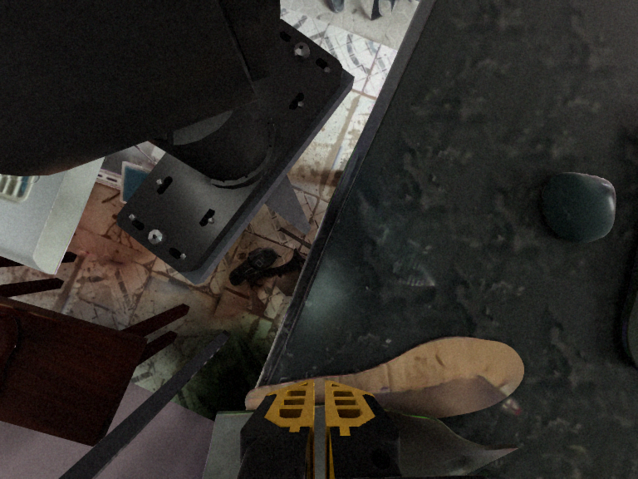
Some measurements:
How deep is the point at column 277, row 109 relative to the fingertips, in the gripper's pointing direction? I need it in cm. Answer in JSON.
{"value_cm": 1.5}
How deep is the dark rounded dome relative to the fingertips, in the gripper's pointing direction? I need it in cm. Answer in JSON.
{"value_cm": 2.6}
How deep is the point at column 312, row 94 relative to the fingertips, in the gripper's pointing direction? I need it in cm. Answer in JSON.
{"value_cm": 1.5}
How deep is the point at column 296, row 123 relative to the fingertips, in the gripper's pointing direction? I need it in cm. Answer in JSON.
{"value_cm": 1.5}
